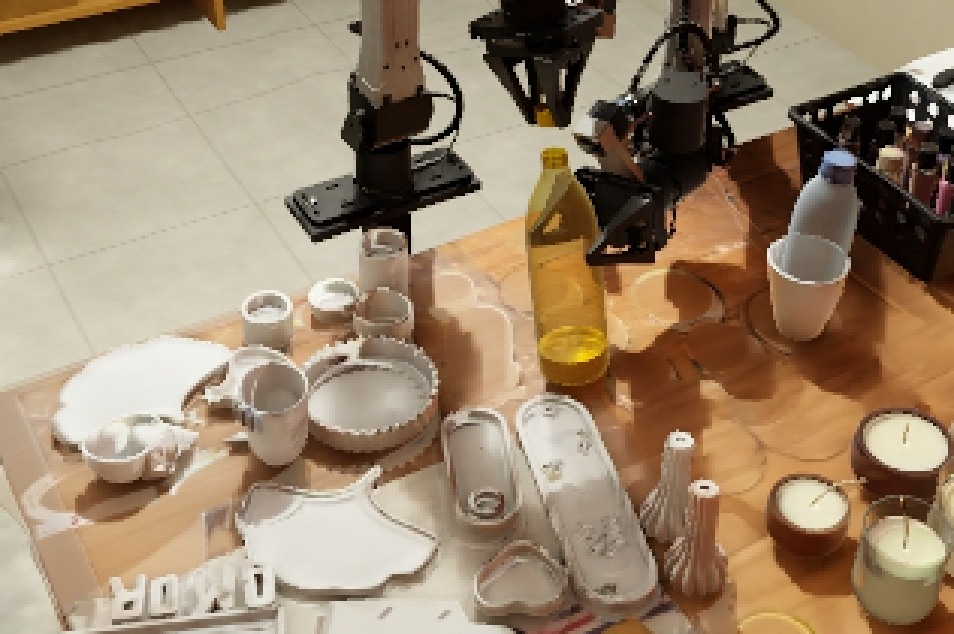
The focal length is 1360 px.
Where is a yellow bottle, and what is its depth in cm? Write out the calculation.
Position in the image: (575, 315)
Opposite edges: (552, 148), (577, 385)
Span in pixels = sqrt((577 - 552)^2 + (385 - 148)^2) = 238 px
Physical span: about 23.3 cm
Depth = focal length * physical span / span in pixels = 1360 * 23.3 / 238 = 133.1 cm
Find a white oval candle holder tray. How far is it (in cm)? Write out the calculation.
Position in the image: (481, 448)
Opposite edges: (449, 477), (515, 464)
Span in pixels = sqrt((515 - 449)^2 + (477 - 464)^2) = 67 px
Physical span: about 5.9 cm
Depth = focal length * physical span / span in pixels = 1360 * 5.9 / 67 = 119.8 cm
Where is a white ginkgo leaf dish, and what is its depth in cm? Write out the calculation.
Position in the image: (282, 532)
Opposite edges: (244, 549), (412, 524)
Span in pixels = sqrt((412 - 244)^2 + (549 - 524)^2) = 170 px
Physical span: about 13.8 cm
Depth = focal length * physical span / span in pixels = 1360 * 13.8 / 170 = 110.4 cm
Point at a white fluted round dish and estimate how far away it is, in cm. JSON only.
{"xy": [360, 375], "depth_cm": 130.1}
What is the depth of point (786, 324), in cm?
137.7
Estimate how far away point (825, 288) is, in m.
1.33
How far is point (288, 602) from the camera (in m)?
1.09
